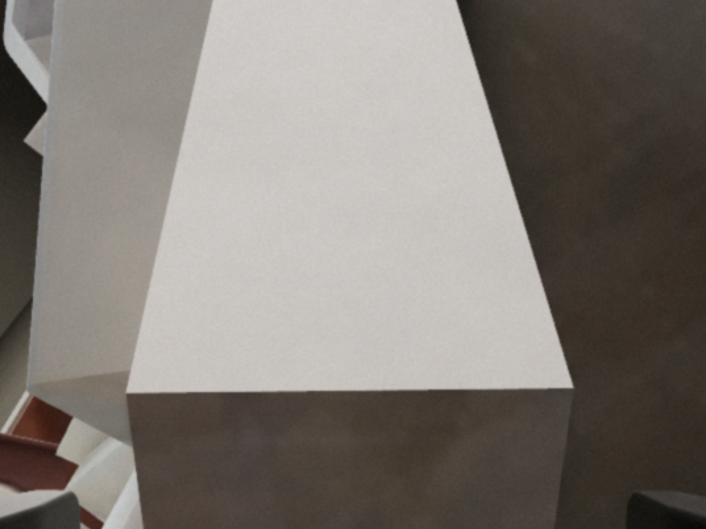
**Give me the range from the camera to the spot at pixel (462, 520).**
3.2 inches

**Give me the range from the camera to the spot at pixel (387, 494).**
3.1 inches

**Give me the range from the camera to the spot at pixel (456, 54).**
4.8 inches

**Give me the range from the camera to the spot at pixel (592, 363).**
6.9 inches

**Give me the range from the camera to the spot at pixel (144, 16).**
14.7 inches

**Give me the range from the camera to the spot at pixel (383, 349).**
3.1 inches

